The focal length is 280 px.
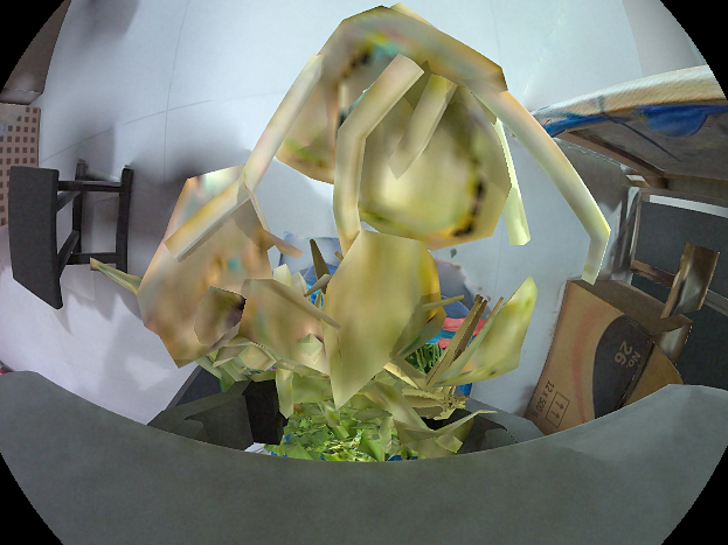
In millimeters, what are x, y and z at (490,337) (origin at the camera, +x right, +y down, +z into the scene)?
(24, 12, 48)

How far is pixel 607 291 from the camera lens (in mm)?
566

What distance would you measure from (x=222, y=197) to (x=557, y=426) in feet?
3.040

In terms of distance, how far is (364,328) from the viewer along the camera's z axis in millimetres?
50

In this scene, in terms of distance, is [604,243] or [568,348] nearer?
[604,243]

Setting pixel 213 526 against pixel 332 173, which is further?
pixel 332 173

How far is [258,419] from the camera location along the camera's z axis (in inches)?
2.68

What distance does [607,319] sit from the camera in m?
0.477

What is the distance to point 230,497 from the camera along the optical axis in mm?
25

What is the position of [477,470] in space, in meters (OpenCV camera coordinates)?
(0.017, 0.029, 0.031)

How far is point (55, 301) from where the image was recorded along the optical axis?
12.46 inches

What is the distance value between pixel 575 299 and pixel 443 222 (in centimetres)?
79.8

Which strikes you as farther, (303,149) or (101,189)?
(101,189)

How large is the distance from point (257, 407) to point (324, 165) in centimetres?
6.7

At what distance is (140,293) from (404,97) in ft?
0.198

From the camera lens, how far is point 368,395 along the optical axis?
7.7 centimetres

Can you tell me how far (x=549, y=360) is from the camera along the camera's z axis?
69.8 centimetres
